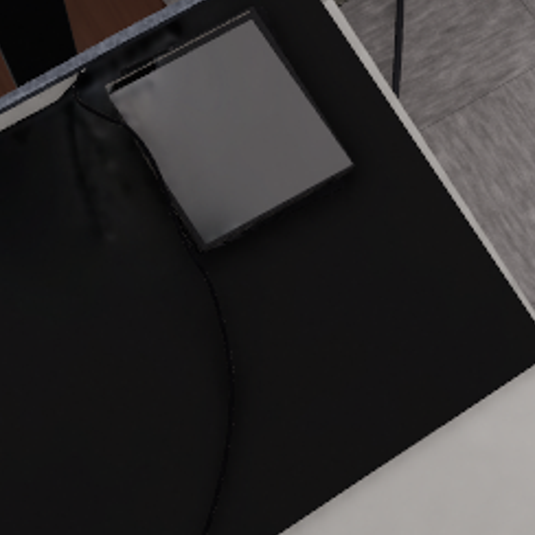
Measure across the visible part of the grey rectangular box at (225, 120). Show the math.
Physical size ≈ 13.6 cm
Endpoints: (181, 41), (280, 219)
Size in the image = √((280 − 181)² + (219 − 41)²) = 204 px
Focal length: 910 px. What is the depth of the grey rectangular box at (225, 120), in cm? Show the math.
Depth = focal length × physical size / size in the image = 910 × 13.6 / 204 = 60.7 cm
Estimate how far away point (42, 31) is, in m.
0.894
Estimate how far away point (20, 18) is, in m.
0.847
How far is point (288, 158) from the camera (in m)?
0.594
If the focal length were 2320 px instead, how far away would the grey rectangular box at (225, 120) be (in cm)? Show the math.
Depth = focal length × physical size / size in the image = 2320 × 13.6 / 204 = 154.7 cm
